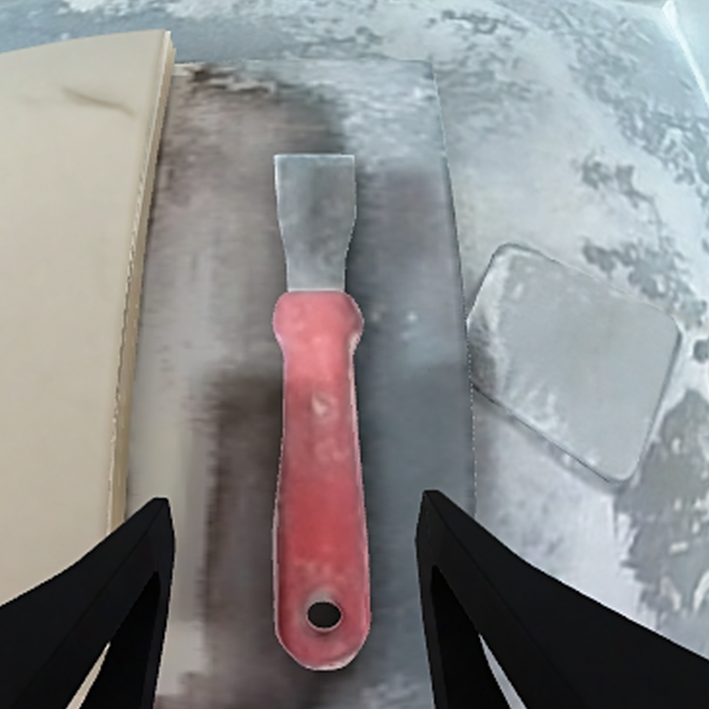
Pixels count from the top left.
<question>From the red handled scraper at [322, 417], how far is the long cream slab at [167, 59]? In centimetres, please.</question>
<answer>15.7 cm.</answer>
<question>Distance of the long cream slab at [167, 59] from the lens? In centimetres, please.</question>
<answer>20.9 cm.</answer>
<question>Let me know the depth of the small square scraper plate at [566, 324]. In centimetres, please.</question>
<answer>24.0 cm.</answer>
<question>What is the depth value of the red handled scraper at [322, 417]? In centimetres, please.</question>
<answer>18.0 cm.</answer>
